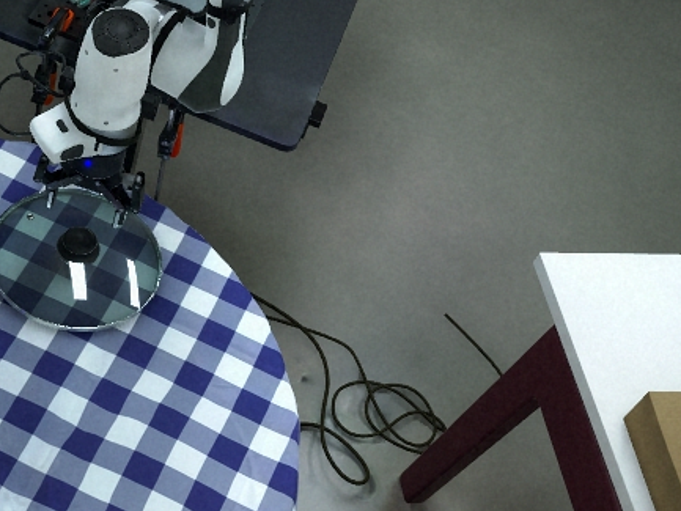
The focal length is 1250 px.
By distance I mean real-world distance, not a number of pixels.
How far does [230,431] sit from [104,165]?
39.3 centimetres

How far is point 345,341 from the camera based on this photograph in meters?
2.75

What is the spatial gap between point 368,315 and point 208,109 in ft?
4.38

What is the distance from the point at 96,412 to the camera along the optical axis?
1.63 m

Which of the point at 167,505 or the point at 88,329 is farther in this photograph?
the point at 88,329

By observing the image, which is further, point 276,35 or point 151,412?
point 276,35

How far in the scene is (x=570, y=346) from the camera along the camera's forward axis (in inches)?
76.74

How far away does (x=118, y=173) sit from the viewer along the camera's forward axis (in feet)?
5.29

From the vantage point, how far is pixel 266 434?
5.525 feet

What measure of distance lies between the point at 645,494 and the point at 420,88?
5.630 feet

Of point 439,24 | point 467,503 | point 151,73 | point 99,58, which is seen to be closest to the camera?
point 99,58

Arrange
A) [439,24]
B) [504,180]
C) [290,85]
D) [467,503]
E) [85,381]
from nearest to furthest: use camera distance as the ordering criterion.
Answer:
[85,381]
[290,85]
[467,503]
[504,180]
[439,24]

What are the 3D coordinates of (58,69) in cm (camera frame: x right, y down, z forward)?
(-67.9, -44.8, 298.7)

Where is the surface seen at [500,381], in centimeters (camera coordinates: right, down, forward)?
(27.5, 21.6, 216.4)

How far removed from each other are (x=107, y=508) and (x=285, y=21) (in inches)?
33.75

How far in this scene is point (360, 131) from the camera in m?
3.16

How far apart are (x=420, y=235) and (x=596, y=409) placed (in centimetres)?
117.7

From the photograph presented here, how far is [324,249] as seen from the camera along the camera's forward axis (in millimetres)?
2894

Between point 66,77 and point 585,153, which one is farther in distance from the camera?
point 585,153

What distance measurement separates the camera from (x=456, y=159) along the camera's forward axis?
3200 millimetres

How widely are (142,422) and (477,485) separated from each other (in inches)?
45.76

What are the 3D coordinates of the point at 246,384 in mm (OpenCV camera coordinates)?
(-130, 178, 1722)

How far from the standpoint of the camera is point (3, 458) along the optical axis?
61.06 inches
